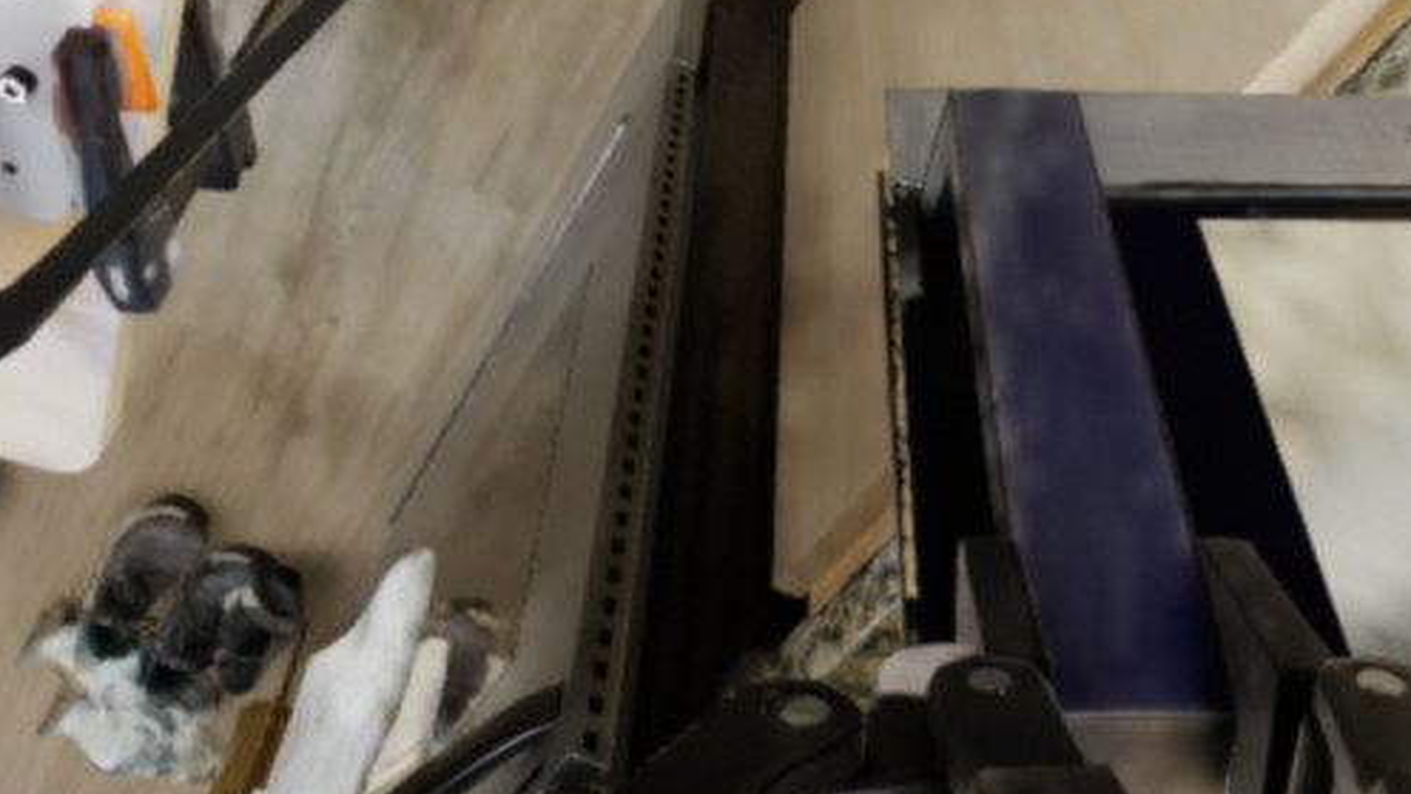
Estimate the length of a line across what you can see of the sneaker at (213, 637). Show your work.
Actual size: about 15.0 cm
Edge pixels: (171, 609), (264, 671)
Size in the image = sqrt((264 - 171)^2 + (671 - 609)^2) = 112 px
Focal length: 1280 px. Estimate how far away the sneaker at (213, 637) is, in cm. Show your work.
Distance from the camera = focal length * actual size / size in the image = 1280 * 15.0 / 112 = 171.4 cm
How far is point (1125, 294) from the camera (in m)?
0.20
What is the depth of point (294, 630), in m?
1.72
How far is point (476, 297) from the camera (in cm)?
145.4
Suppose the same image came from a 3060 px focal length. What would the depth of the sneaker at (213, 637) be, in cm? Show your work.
Distance from the camera = focal length * actual size / size in the image = 3060 * 15.0 / 112 = 409.8 cm
